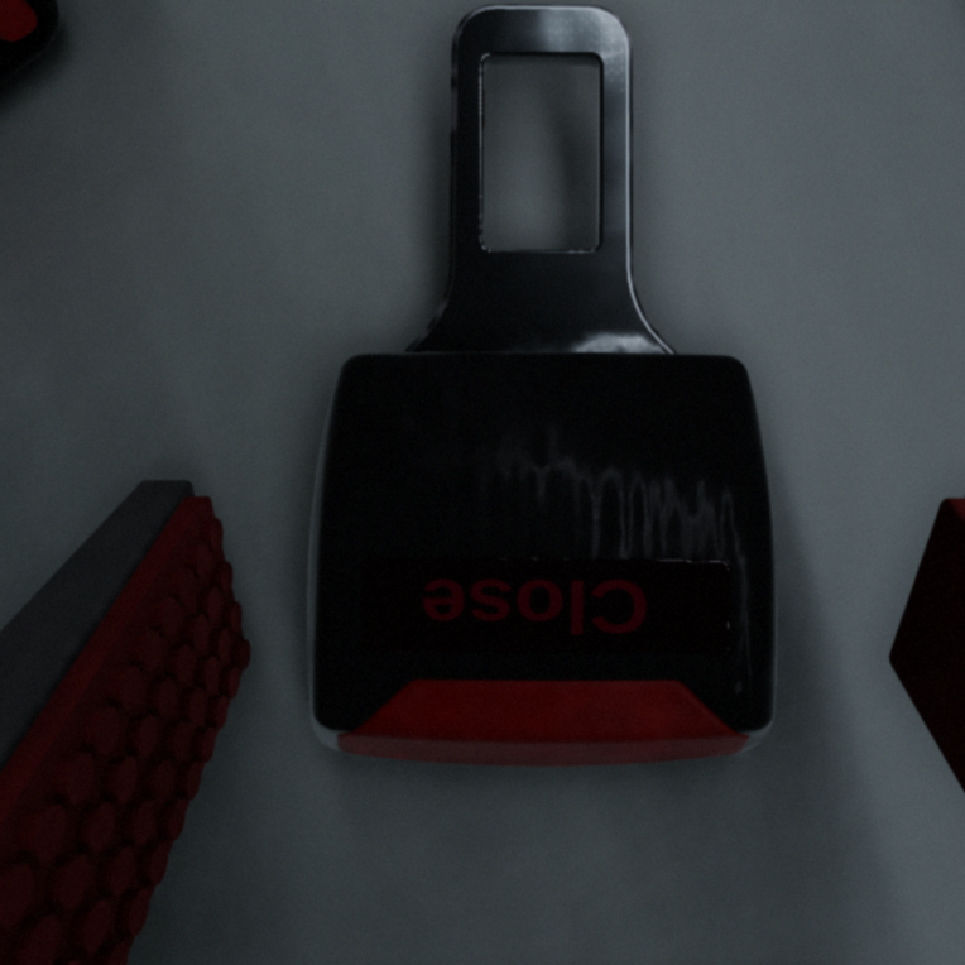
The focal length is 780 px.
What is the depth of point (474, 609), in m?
0.076
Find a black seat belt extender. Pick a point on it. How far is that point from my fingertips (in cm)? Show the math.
Where the fingertips would meet: at (571, 545), depth ≈ 8.5 cm
Black seat belt extender: at (533, 605), depth ≈ 7.6 cm
Forward = object depth - fingertip depth = 7.6 - 8.5 = -0.9 cm
Right of the fingertips ≈ -0.4 cm
Down from the fingertips ≈ 0.5 cm
Distance = √(forward² + right² + down²) = √((-0.9)² + (-0.4)² + 0.5²) = 1.1 cm
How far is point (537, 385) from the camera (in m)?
0.081
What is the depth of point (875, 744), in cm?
10.6
